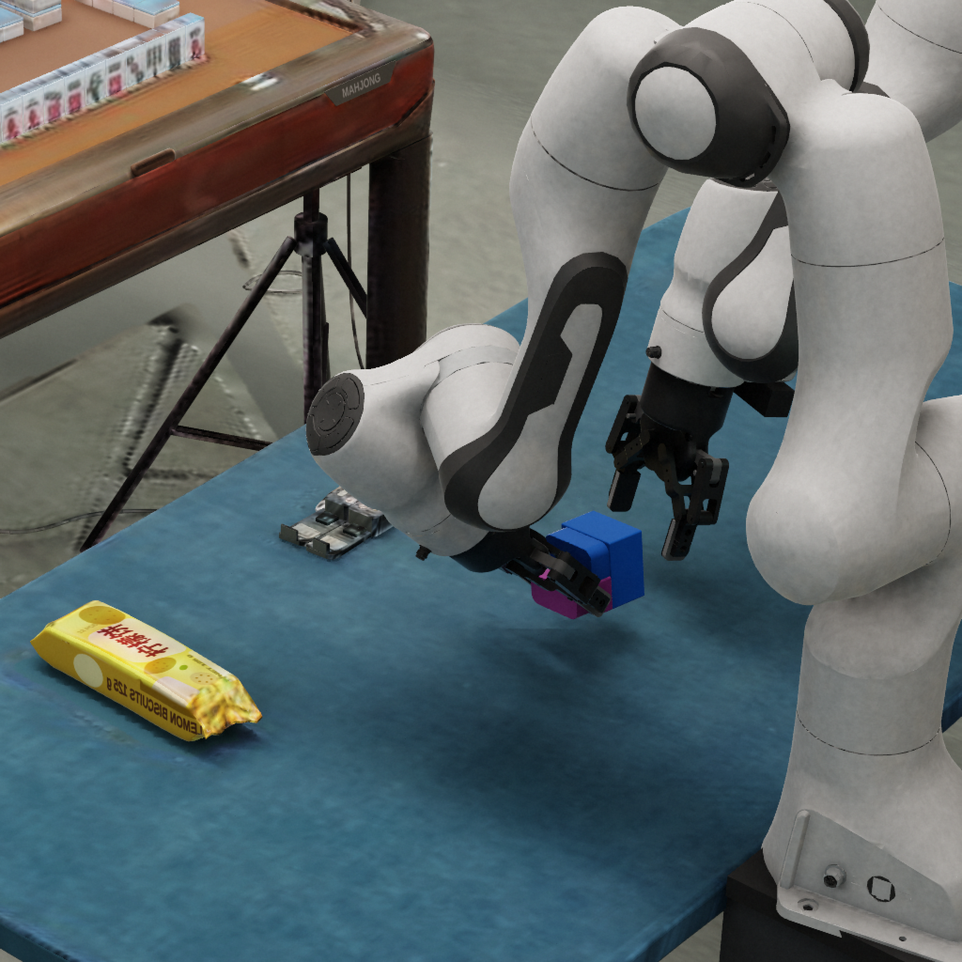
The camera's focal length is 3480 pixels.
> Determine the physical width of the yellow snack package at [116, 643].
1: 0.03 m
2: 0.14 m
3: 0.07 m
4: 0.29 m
3
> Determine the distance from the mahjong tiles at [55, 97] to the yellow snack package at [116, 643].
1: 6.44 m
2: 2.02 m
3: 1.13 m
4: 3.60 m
3
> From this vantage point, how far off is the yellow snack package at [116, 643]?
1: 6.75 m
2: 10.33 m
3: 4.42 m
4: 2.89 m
4
